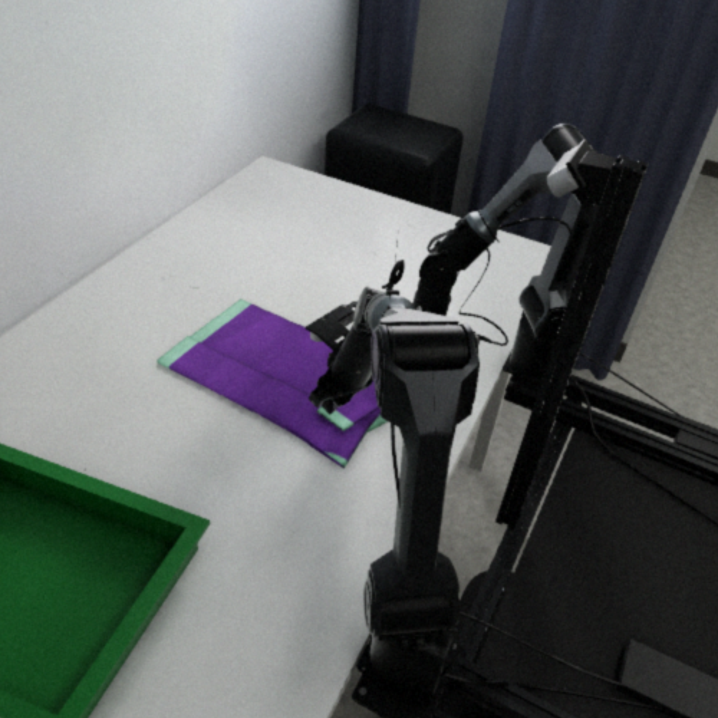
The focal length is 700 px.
1. From this vantage point, how far off is the tub at <25, 596>?
Approximately 2.9 ft
2. distance the tub at <25, 596> and the surface at <302, 702>
Approximately 1.2 ft
3. Need depth of the surface at <401, 101> from the camera.
Approximately 6.9 ft
4. camera to the surface at <432, 19> distance pls
Approximately 6.8 ft
5. If I drew a straight line from the surface at <638, 148> to the surface at <401, 101>, how long would it be?
Approximately 2.3 ft
6. What's the straight distance from the surface at <432, 19> over to the surface at <577, 655>?
Approximately 6.0 ft
7. distance from camera to the surface at <638, 148>?
Approximately 6.1 ft
